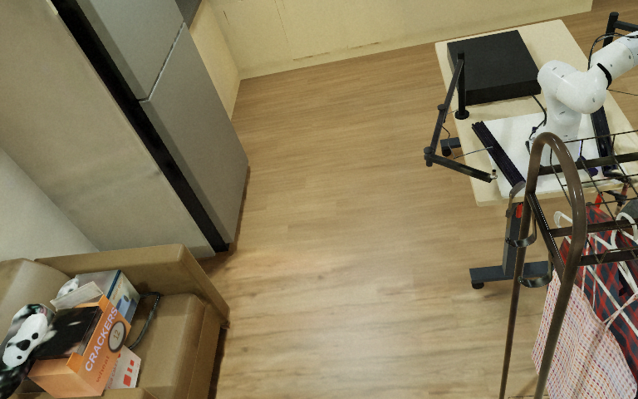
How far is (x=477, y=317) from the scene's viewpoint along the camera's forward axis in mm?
2304

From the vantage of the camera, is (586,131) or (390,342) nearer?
(586,131)

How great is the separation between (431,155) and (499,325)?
1137 mm

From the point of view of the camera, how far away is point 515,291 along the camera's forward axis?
1.21 metres

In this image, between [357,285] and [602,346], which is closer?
[602,346]

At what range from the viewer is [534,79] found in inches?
83.13

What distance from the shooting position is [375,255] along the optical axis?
269.5 cm

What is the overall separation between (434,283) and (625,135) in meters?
1.11

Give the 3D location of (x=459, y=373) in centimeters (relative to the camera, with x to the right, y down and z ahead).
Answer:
(64.4, 79.6, 214.5)

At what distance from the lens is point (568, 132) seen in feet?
5.50

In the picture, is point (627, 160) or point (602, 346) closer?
point (627, 160)

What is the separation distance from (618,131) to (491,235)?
87.9 cm

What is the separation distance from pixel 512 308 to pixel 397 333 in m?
1.14

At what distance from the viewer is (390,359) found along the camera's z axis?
2263 millimetres

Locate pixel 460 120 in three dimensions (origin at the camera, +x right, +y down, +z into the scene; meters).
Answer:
(0.657, -0.368, 2.174)

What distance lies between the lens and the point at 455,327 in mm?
2298

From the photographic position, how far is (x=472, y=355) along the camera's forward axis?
218.7 centimetres
